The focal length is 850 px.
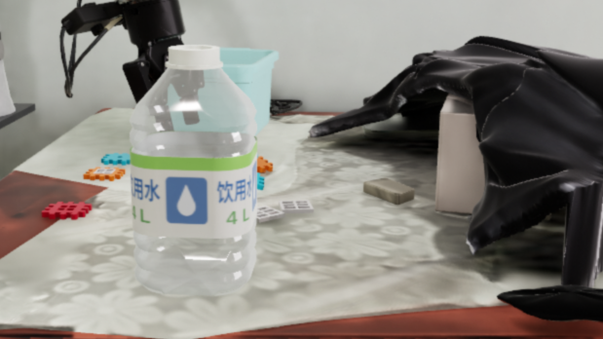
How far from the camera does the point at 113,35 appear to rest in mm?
1594

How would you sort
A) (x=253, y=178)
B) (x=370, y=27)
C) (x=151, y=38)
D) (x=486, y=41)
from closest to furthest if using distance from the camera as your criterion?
(x=253, y=178), (x=151, y=38), (x=486, y=41), (x=370, y=27)

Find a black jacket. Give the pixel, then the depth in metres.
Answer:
(537, 107), 0.865 metres

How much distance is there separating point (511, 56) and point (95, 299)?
2.416ft

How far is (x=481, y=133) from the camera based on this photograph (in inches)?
35.25

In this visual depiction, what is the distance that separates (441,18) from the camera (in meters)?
1.571

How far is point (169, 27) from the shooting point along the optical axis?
3.579 ft

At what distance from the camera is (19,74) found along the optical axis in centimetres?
161.6

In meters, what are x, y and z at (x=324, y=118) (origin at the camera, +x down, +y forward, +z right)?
(-0.093, 1.546, 0.043)

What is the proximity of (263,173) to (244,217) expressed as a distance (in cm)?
42.4

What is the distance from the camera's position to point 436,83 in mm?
1070

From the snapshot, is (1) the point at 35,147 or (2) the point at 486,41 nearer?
(2) the point at 486,41

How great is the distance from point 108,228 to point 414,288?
0.347m

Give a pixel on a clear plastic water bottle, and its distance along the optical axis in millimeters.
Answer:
(184,171), 704 millimeters

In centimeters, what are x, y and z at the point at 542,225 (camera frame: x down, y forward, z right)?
(6.3, 94.7, 26.9)

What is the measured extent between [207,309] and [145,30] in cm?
49.2

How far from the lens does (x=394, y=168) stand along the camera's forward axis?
1192mm

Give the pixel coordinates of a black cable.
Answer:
[282, 103]

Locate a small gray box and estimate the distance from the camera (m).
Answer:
[386,192], 1.026 m

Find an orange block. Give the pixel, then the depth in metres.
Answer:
(102, 173), 1.111 metres

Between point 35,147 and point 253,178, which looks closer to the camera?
point 253,178

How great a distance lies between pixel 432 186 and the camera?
1.100 metres

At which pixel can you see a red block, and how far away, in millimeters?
(81, 208), 960 millimeters
